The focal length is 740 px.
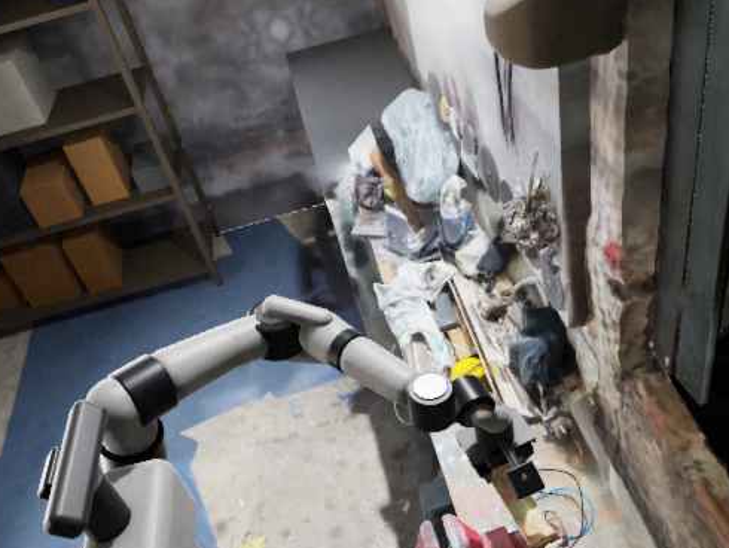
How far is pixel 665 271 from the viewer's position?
3.631 ft

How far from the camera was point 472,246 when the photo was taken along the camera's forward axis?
1.678 meters

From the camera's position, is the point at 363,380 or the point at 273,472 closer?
the point at 363,380

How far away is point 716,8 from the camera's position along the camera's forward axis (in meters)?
0.796

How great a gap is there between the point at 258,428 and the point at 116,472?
1795mm

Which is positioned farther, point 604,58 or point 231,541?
point 231,541

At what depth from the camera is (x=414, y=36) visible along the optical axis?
211.6 cm

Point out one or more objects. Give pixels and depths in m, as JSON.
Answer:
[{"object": "white rag", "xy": [406, 291], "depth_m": 1.715}]

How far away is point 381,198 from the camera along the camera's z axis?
6.765ft

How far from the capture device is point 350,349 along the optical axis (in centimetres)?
106.0

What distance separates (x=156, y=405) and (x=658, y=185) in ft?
2.477

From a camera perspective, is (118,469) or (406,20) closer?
(118,469)

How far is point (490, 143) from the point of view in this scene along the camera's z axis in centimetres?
153.5

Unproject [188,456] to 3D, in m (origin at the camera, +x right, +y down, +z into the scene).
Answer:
(-0.655, 0.678, 2.746)

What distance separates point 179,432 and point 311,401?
1.727ft

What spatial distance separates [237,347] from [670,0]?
2.383 feet

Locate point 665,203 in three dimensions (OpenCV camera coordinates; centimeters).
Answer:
(42.4, -10.0, 104.4)

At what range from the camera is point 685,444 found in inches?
44.95
